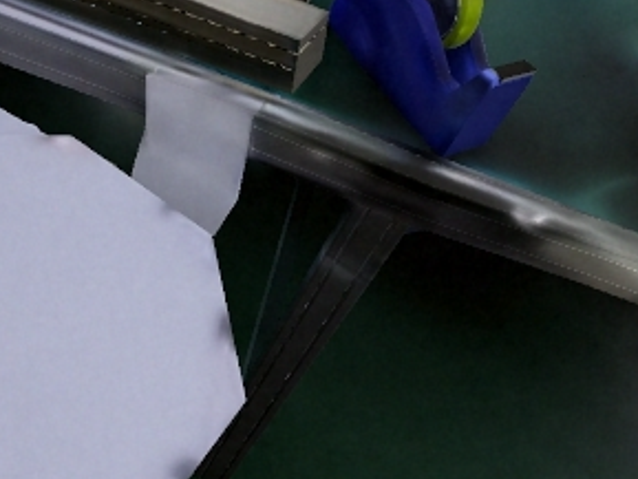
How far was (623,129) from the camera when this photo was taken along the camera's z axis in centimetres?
91.0

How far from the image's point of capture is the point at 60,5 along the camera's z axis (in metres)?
0.733

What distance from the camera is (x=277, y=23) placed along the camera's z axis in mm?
735

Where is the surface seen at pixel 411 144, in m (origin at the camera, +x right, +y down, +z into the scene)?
(0.086, -0.089, 0.790)

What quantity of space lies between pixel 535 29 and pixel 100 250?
1.912 ft

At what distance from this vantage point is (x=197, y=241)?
678 millimetres

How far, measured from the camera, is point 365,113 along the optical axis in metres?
0.794

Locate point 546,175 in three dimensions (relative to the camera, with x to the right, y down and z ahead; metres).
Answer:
(0.220, -0.062, 0.826)

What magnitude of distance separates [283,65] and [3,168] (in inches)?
10.39

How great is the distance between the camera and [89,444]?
554 mm

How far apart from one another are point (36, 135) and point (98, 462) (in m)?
0.288

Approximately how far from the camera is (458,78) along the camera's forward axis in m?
0.808

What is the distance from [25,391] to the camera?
0.560m

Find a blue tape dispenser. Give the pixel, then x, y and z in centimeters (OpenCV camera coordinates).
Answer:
(449, 84), at (11.6, -13.9, 75.9)

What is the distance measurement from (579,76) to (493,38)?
105 mm
